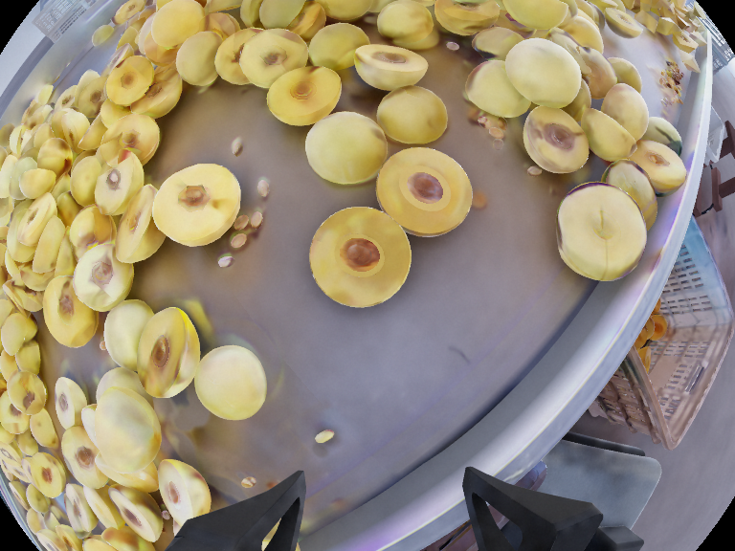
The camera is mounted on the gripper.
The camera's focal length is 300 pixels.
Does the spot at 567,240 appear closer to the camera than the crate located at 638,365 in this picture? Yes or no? Yes.
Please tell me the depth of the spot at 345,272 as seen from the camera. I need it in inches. 7.1 in.
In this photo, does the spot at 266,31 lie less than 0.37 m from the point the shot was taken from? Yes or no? Yes.
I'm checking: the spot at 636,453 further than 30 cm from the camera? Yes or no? Yes.
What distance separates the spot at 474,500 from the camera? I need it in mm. 104 mm.
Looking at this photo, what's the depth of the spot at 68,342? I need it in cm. 18.1 cm.
